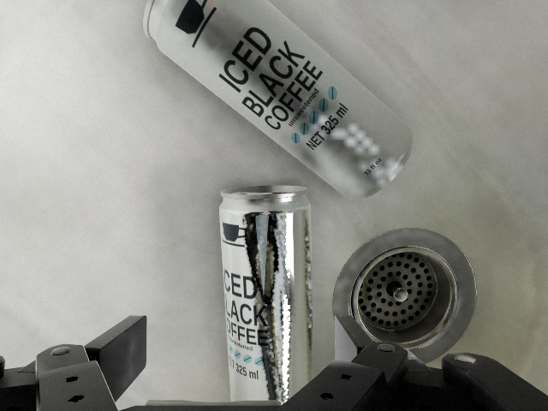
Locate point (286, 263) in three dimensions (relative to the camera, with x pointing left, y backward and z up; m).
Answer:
(-0.007, -0.186, -0.033)

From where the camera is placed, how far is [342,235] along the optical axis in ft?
0.813

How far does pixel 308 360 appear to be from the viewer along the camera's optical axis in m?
0.206

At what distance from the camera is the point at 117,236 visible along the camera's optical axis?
0.229m

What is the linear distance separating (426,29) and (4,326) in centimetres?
30.7

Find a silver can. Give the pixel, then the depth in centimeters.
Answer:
(276, 306), 18.7 centimeters

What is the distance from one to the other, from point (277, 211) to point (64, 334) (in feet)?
0.584

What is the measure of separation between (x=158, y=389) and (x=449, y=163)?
0.273m

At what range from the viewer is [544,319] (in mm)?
254

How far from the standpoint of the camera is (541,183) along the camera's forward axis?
0.209 metres

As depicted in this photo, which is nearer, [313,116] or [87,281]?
[313,116]

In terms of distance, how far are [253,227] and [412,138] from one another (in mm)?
104

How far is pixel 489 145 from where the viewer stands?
220mm

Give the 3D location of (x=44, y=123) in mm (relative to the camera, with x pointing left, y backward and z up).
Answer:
(147, -210, 52)

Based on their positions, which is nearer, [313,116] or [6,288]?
[313,116]

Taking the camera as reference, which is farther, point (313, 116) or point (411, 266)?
point (411, 266)

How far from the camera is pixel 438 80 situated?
20.7 centimetres

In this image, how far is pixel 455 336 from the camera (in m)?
0.268
